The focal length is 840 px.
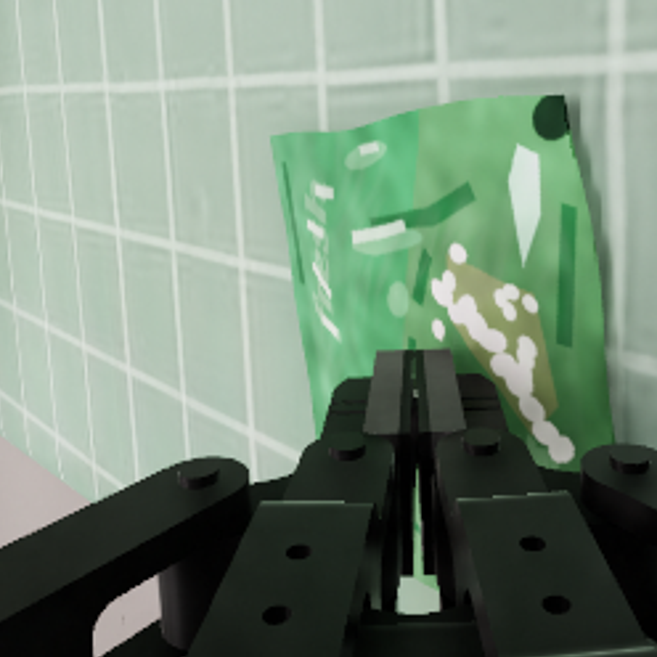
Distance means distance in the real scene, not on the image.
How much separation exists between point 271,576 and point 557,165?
3.24 inches

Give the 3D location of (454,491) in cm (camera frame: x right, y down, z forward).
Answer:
(1.5, 1.9, 10.3)

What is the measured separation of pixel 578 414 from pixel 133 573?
0.077 meters

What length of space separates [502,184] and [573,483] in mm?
55

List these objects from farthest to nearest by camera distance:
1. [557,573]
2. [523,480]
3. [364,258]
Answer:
[364,258] > [523,480] > [557,573]

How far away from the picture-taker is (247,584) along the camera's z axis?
0.081 m

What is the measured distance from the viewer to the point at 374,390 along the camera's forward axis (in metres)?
0.135

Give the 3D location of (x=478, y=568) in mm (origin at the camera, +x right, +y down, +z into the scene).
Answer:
(14, 21, 80)

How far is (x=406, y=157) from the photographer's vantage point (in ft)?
0.530

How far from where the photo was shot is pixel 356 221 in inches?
6.90

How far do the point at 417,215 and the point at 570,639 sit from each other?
0.101 meters

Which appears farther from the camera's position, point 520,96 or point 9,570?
point 520,96

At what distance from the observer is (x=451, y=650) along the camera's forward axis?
79 millimetres

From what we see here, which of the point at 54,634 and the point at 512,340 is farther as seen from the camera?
the point at 512,340

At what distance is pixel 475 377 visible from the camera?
0.486ft

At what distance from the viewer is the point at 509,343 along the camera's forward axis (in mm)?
147

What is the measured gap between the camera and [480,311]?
0.490 ft

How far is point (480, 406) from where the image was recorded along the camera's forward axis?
0.448ft

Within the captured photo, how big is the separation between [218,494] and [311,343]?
0.322 feet

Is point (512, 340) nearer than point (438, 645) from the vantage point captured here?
No

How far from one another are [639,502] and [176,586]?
5.6 centimetres

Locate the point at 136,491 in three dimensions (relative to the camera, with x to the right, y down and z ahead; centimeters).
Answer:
(-2.2, 1.9, 10.9)

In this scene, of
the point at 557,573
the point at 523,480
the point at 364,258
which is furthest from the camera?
the point at 364,258
